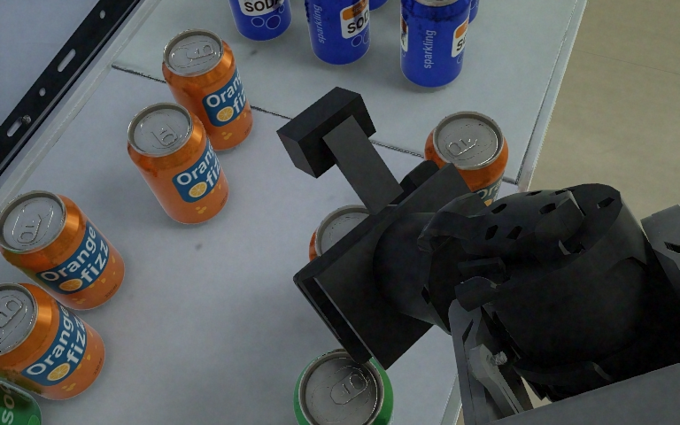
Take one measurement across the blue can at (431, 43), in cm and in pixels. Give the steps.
Real size: about 6.4 cm
Edges: (400, 43), (465, 43)
Apparent size = 465 - 400 = 65 px
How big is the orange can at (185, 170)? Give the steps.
Real size: about 11.9 cm
Edges: (144, 107), (214, 215)
Apparent size = sqrt((214 - 144)^2 + (215 - 107)^2) = 129 px
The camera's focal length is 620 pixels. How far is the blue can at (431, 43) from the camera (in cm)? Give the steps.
Depth = focal length * real size / apparent size = 620 * 6.4 / 65 = 61.0 cm
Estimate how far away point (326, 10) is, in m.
0.602
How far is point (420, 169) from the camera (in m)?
0.372
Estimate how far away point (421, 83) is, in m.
0.640
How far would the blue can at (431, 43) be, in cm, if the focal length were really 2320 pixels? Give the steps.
Depth = focal length * real size / apparent size = 2320 * 6.4 / 65 = 228.4 cm
